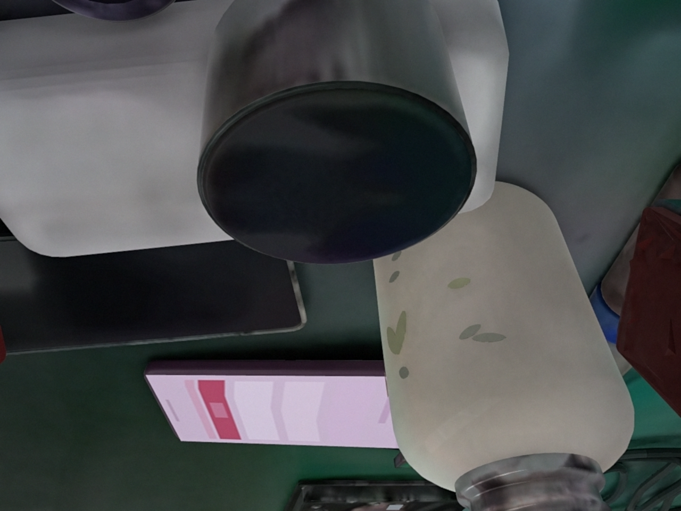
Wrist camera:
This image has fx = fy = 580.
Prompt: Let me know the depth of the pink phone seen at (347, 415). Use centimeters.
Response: approx. 30.5 centimetres

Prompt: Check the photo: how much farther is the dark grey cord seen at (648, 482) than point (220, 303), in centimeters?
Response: approx. 22.3 centimetres

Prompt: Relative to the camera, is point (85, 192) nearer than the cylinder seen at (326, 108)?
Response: no

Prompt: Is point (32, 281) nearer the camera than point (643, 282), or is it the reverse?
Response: point (643, 282)

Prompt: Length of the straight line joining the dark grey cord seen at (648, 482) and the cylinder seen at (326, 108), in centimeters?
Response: approx. 49.0 centimetres

